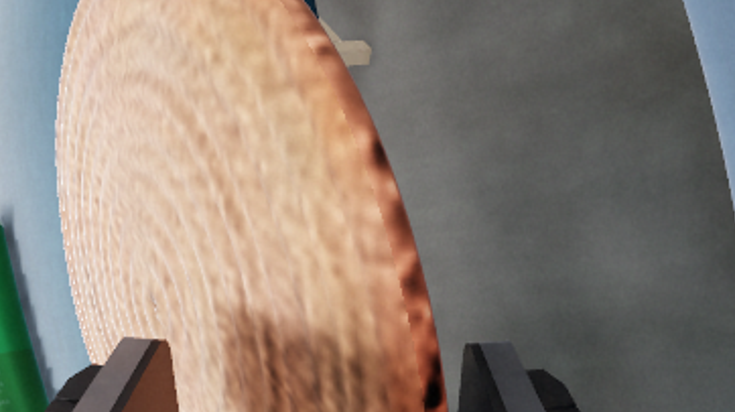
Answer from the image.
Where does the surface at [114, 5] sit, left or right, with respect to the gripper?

left

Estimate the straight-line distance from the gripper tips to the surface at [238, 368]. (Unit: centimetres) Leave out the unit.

1.5

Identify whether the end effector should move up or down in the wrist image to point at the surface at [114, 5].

up

